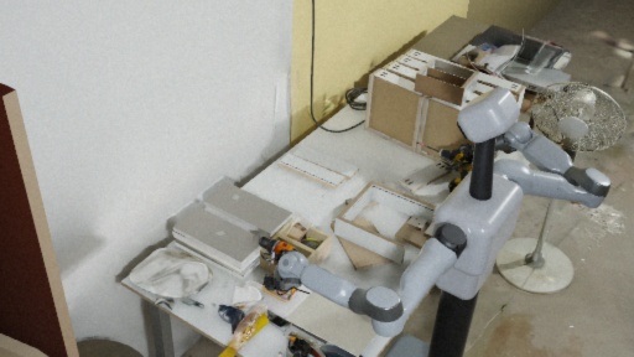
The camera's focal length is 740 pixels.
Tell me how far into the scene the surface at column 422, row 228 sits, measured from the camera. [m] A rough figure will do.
2.9 m.
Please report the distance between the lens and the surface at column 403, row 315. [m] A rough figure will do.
2.0 m or so.
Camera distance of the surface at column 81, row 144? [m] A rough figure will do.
Looks like 2.4 m.
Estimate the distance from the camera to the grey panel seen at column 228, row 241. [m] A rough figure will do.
The grey panel seen at column 228, row 241 sits about 2.7 m away.
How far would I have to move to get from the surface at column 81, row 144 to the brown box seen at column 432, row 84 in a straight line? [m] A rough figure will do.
Looks like 1.5 m.
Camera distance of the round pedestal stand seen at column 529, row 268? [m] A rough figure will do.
That's 4.0 m.
